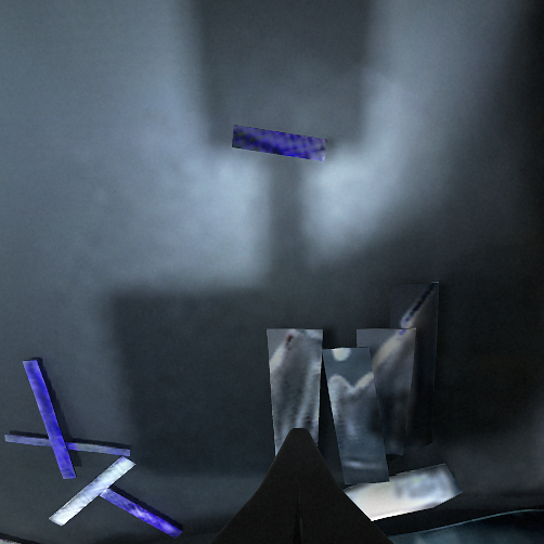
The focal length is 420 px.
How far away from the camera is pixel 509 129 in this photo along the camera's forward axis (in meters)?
0.103

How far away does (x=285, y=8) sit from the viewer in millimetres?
97

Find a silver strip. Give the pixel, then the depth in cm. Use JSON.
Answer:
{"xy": [289, 401], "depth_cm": 12.9}

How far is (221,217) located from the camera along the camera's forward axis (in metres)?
0.113

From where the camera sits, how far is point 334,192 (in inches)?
4.32

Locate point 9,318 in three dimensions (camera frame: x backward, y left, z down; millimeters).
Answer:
(-126, 75, 13)

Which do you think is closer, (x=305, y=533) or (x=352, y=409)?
(x=305, y=533)

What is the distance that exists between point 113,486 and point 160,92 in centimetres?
12.7

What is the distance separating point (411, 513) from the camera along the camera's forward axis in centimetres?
14.7

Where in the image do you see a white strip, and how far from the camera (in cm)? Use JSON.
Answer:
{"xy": [88, 496], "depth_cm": 14.5}

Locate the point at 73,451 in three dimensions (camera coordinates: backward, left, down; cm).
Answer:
(-14.2, 6.5, 6.0)

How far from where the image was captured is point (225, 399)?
0.133 metres

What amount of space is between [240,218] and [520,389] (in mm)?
103

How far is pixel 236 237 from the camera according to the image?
115 mm

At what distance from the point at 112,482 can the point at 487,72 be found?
0.540ft

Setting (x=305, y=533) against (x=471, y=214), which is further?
(x=471, y=214)

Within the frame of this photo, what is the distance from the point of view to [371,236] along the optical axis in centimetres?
11.3

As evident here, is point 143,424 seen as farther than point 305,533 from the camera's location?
Yes
